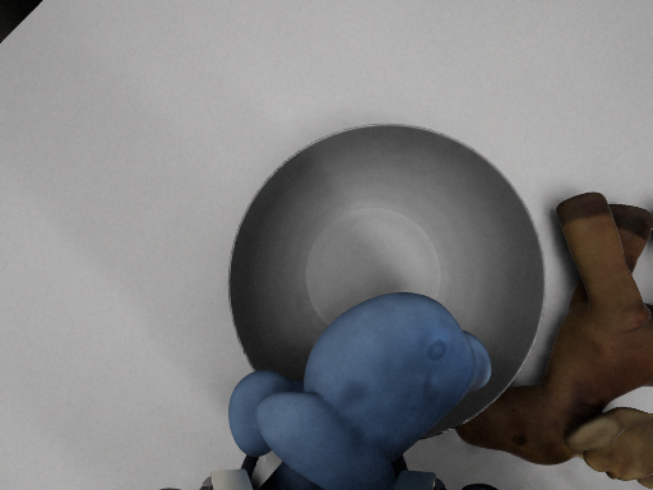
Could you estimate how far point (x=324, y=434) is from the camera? approx. 139 millimeters
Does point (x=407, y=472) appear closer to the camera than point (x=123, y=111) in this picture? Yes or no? yes
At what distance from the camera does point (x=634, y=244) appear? approx. 264 millimeters
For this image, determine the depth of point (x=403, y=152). approx. 248 millimeters
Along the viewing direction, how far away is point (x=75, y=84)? approx. 285 millimeters
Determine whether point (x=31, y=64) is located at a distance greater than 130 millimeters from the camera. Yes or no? yes
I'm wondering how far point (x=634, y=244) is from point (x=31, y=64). approx. 423 millimeters
